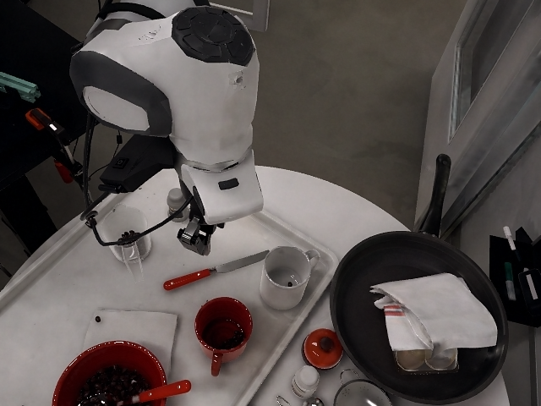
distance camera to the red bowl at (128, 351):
0.755 metres.
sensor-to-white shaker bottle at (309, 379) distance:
0.733 metres.
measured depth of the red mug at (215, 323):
0.834 metres.
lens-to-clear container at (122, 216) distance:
0.867 metres.
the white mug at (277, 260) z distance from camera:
0.862 metres.
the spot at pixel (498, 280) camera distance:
1.099 metres.
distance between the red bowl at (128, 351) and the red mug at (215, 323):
0.152 metres.
